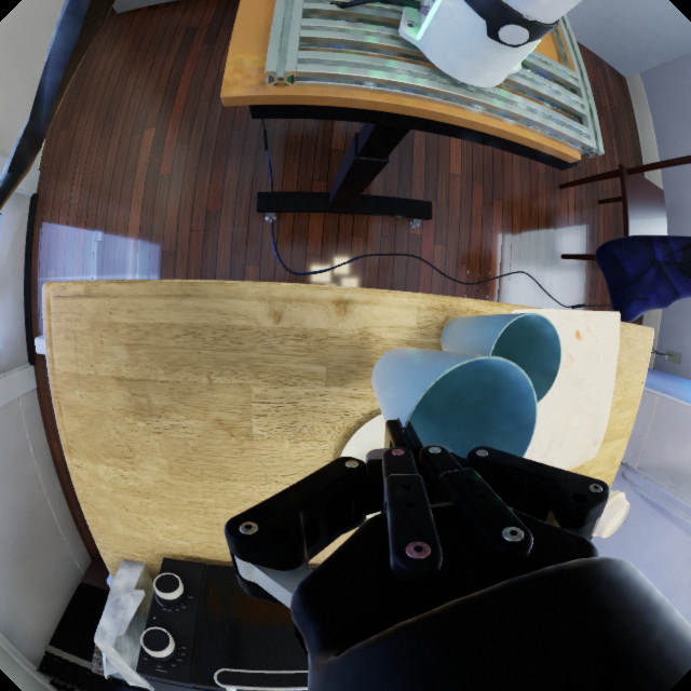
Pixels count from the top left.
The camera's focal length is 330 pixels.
Q: Of the surface at (x=634, y=296) and the surface at (x=364, y=35), which is a longer way from the camera?
A: the surface at (x=634, y=296)
Q: Can you tell how far the surface at (x=93, y=349) is from the camera?
A: 303 millimetres
Q: Using depth, how far is the surface at (x=148, y=606) from the surface at (x=634, y=296)?
A: 1550 millimetres
Q: Which one is closer to the lens, the surface at (x=148, y=606) or the surface at (x=202, y=92), in this image?
A: the surface at (x=148, y=606)
